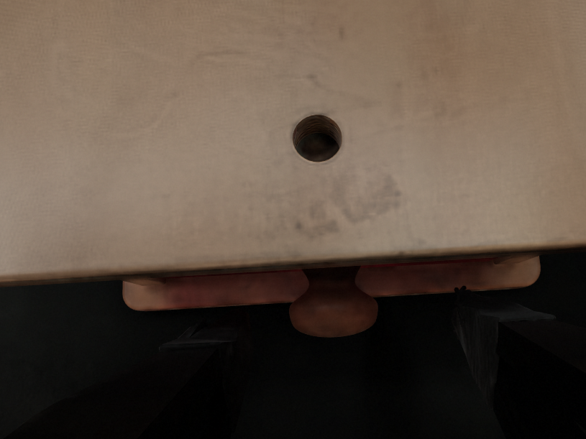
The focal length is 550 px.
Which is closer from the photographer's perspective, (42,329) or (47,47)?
(47,47)

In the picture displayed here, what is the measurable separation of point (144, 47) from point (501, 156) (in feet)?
0.223

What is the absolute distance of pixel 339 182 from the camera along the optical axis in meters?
0.097

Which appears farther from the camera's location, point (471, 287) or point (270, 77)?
point (471, 287)

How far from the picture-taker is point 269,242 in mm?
96

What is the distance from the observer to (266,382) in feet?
0.647

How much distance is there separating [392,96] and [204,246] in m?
0.043

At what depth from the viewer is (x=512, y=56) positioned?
100mm

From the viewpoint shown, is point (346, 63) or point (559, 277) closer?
point (346, 63)

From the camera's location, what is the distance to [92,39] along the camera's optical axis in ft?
0.346

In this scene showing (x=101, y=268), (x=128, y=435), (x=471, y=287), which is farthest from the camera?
(x=471, y=287)

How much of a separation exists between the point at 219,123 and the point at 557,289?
0.503 ft

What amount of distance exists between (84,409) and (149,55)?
0.205ft

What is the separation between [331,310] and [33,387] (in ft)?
0.422

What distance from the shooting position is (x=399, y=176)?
97 mm

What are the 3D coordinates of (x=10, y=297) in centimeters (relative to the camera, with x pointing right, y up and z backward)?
(-10.4, -2.9, -20.9)

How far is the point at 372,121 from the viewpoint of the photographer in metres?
0.099

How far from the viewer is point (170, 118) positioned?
10.2 cm

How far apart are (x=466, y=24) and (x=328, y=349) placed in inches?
5.07

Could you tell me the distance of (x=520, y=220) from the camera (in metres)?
0.094

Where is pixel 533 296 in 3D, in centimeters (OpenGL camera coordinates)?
(8.9, -2.8, -19.7)

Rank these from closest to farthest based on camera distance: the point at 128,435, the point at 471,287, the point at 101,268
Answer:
1. the point at 128,435
2. the point at 101,268
3. the point at 471,287

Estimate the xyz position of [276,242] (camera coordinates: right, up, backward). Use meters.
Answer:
(-0.003, -0.004, -0.096)
